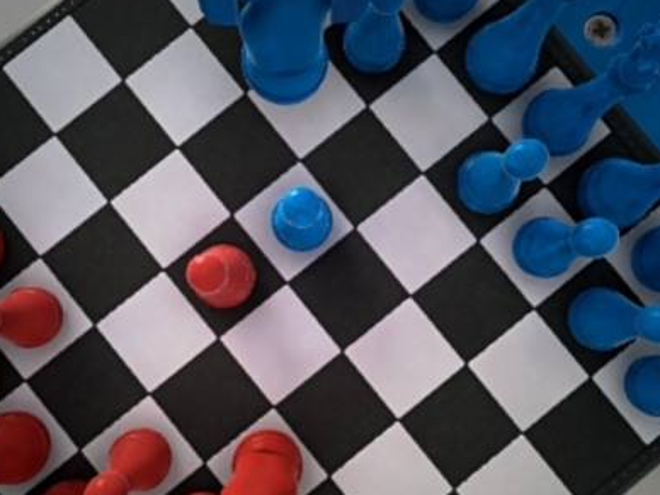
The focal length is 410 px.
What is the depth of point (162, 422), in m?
0.099
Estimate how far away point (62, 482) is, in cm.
9.8
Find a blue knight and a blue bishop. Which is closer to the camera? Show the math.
Blue knight: pixel (283, 31), depth ≈ 6.7 cm
Blue bishop: pixel (630, 198), depth ≈ 9.1 cm
Depths: 6.7 < 9.1
Closer: blue knight
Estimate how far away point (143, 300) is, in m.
0.100
